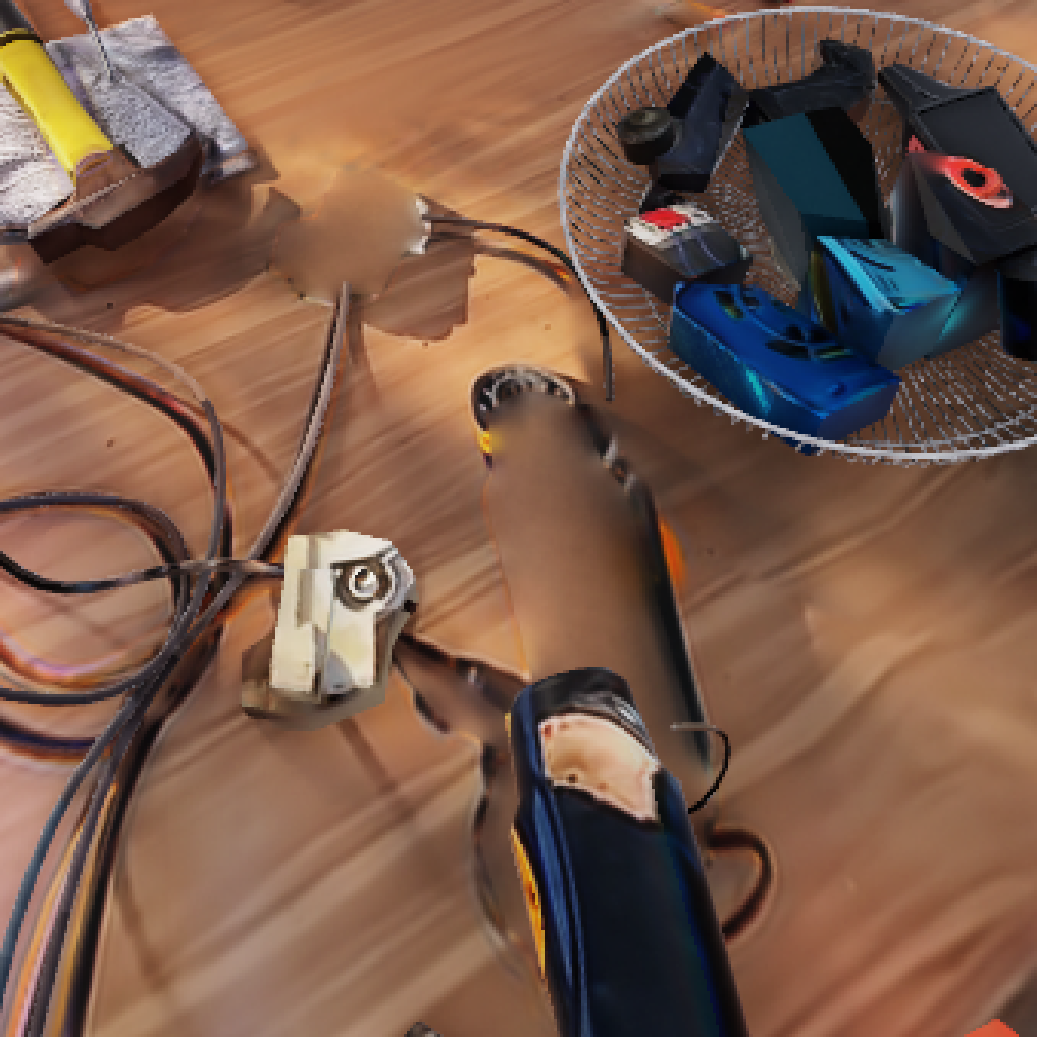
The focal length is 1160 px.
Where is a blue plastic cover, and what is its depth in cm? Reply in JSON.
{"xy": [766, 380], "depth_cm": 58.9}
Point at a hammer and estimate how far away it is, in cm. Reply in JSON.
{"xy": [117, 209], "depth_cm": 63.5}
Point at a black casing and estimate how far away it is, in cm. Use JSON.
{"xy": [974, 203], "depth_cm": 62.8}
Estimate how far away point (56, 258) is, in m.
0.64
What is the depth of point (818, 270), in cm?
61.4
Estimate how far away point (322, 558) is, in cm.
53.1
